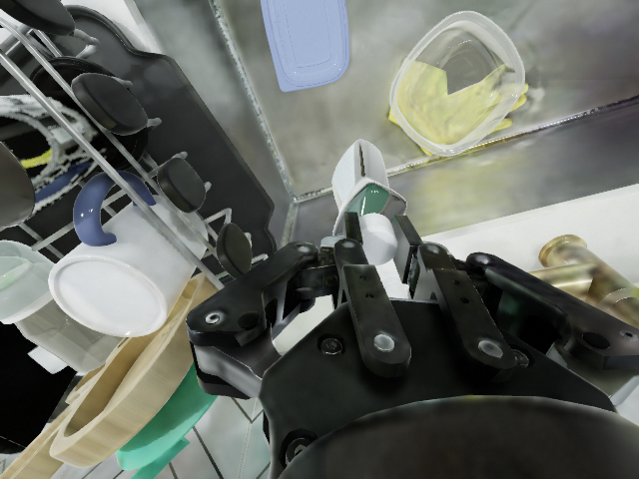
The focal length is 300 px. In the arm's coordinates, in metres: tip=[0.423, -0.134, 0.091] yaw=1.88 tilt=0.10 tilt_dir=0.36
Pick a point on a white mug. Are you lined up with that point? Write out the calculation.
White mug: at (136, 298)
Going straight down, the gripper lands at: (365, 203)
Error right in the image ≈ -0.161 m
Error up in the image ≈ -0.074 m
Image right, in the arm's axes = (cos(yaw), sin(yaw)) = (cos(1.88), sin(1.88)) = (-0.304, 0.953)
Image up, in the arm's axes = (-sin(yaw), cos(yaw)) = (-0.953, -0.304)
Move = error right · image right + error up · image up = -0.161 · (-0.304, 0.953) + (-0.074) · (-0.953, -0.304) = (0.119, -0.131) m
Goal = tip + move = (0.423, -0.134) + (0.119, -0.131) = (0.542, -0.265) m
Distance to move = √(0.119² + (-0.131)²) = 0.177 m
Lined up (within 0.02 m)? 0.177 ≥ 0.02, so no
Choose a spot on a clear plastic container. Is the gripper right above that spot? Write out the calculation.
Clear plastic container: at (450, 90)
Going straight down, the gripper lands at: (365, 203)
Error right in the image ≈ 0.171 m
Error up in the image ≈ 0.035 m
Image right, in the arm's axes = (cos(yaw), sin(yaw)) = (cos(1.88), sin(1.88)) = (-0.304, 0.953)
Image up, in the arm's axes = (-sin(yaw), cos(yaw)) = (-0.953, -0.304)
Move = error right · image right + error up · image up = 0.171 · (-0.304, 0.953) + 0.035 · (-0.953, -0.304) = (-0.085, 0.152) m
Goal = tip + move = (0.423, -0.134) + (-0.085, 0.152) = (0.338, 0.018) m
Distance to move = √((-0.085)² + 0.152²) = 0.174 m
Lined up (within 0.02 m)? 0.174 ≥ 0.02, so no
